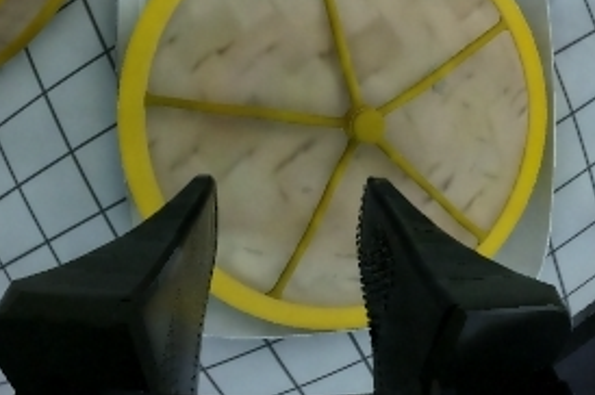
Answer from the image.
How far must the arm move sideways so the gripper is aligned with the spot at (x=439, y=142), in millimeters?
Right: 69 mm.
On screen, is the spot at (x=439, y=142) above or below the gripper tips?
Above.
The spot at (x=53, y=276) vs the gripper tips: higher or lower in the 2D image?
Lower.
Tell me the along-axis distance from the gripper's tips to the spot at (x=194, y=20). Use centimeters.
8.9 cm.
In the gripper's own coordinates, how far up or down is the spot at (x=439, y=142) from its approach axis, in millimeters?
Down: 12 mm.
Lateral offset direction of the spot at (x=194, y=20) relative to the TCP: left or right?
Left.
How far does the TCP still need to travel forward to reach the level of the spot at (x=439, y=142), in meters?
0.063 m.
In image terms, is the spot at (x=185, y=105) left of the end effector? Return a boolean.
True
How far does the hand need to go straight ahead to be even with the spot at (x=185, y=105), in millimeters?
69 mm.
